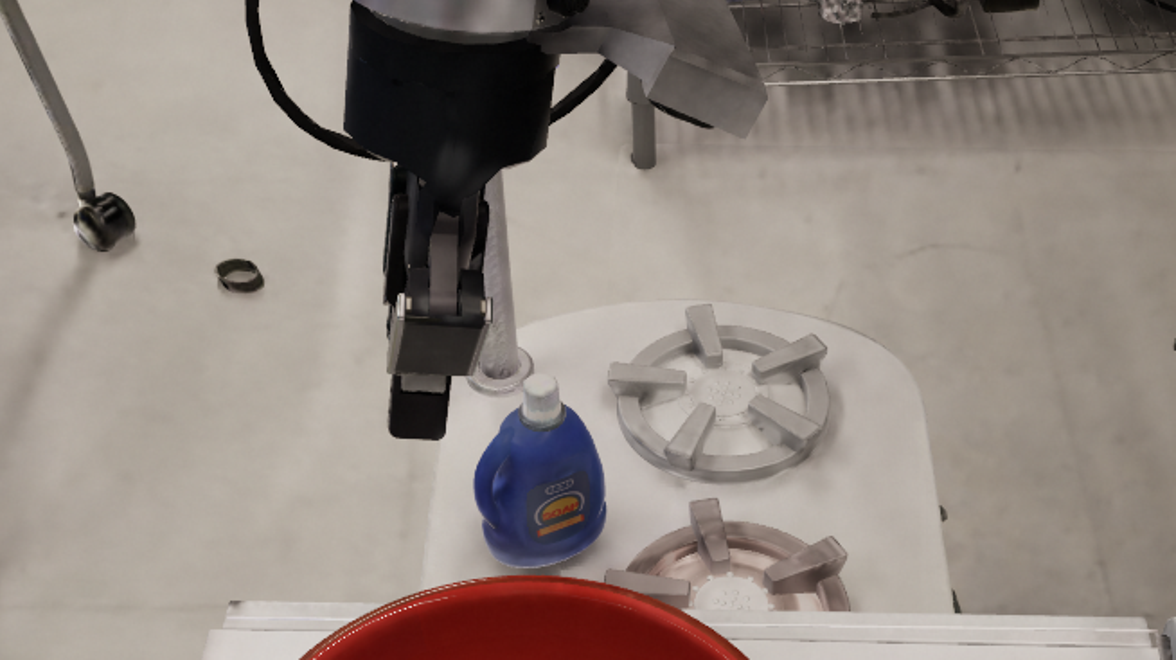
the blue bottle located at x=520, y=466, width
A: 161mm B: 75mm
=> B
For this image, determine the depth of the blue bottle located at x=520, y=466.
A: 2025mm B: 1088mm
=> B
